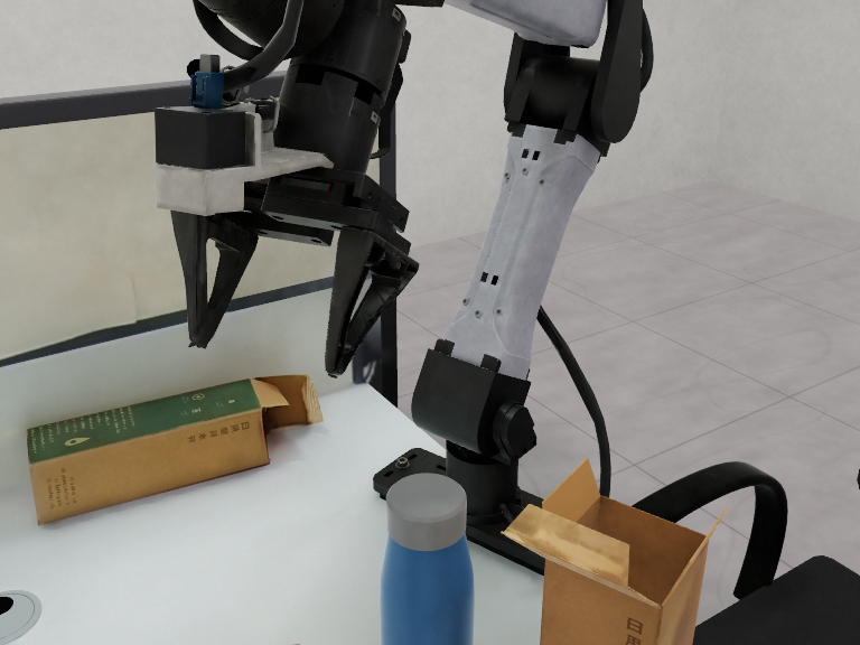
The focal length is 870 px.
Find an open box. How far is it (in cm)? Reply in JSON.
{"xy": [192, 442], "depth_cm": 79.5}
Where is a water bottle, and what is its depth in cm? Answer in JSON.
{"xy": [429, 582], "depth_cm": 47.0}
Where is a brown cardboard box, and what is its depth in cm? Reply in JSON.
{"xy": [605, 541], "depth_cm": 35.0}
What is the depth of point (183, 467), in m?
0.800
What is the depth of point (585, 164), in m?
0.686
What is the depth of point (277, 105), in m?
0.426
